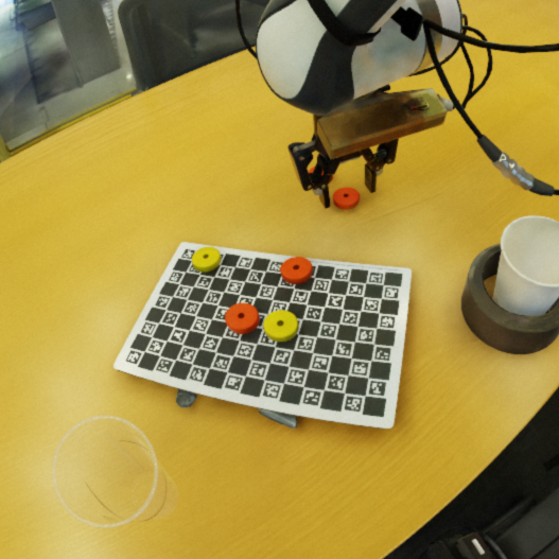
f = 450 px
(1) In this picture, how far from the camera is the white cup near [537, 272]?
Solution: 450 millimetres.
(2) Of the two, the clear cup near [135, 486] and the checkered board near [180, 352], which is closest to the camera?
Solution: The clear cup.
(3) how much further back is the surface at [55, 147] compared to the surface at [453, 192]
Solution: 210 millimetres.
(4) Guess how far the tape roll near [481, 318] is from the lens.
Solution: 433 millimetres.
(5) For the log: distance between the checkered board near [180, 352] and the tape roll near [481, 318]?
Solution: 316 millimetres.
(6) How far from the camera would you say the surface at [188, 436] is?
Solution: 444 millimetres.
(7) Is distance camera to the surface at [2, 472] smaller than 300 millimetres?
Solution: No.
(8) Along the camera's optical axis, how much farther is the surface at [556, 444] than the surface at [455, 133]?
Solution: 554 millimetres.
